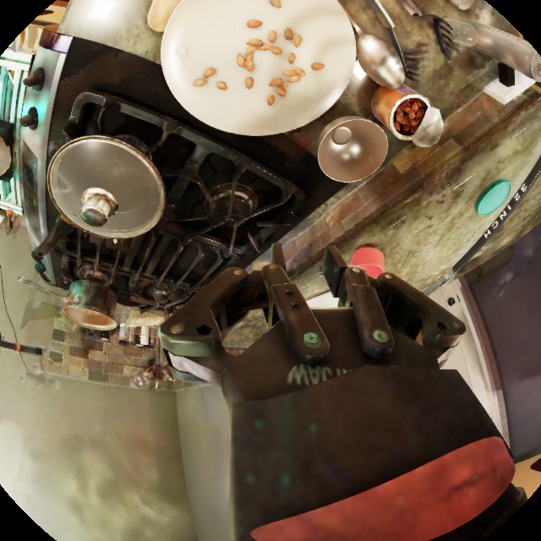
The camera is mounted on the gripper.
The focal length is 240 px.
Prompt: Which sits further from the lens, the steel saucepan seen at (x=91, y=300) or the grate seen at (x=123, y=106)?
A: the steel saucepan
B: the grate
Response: A

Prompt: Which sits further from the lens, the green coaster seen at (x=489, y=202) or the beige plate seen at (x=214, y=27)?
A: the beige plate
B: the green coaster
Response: B

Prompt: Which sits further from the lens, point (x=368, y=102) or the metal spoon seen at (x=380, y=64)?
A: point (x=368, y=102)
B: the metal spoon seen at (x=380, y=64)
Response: A

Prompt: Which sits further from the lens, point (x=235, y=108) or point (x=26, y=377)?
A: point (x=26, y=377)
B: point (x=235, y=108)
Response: A

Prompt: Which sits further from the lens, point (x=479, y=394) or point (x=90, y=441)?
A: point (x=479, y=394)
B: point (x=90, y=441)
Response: A

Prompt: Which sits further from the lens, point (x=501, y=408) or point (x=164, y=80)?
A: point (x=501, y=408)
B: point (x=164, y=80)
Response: A

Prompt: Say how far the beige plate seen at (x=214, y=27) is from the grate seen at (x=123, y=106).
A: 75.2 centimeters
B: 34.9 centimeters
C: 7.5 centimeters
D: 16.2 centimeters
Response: D

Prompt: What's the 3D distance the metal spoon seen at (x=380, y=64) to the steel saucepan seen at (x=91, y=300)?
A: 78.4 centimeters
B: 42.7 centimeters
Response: A

